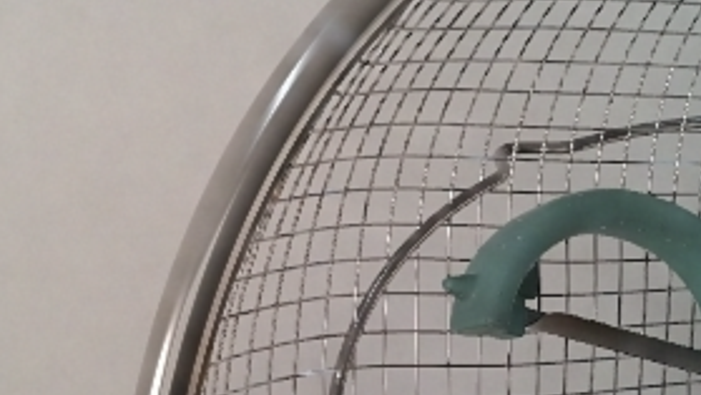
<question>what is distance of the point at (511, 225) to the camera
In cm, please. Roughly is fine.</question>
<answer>about 17 cm</answer>
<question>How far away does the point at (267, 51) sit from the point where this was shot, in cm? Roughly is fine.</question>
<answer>about 24 cm</answer>
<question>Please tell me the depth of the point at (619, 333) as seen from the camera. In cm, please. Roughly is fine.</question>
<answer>about 17 cm</answer>
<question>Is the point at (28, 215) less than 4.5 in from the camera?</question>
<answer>no</answer>
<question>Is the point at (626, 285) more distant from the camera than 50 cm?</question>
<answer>no</answer>
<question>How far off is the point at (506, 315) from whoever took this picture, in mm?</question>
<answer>about 156 mm</answer>
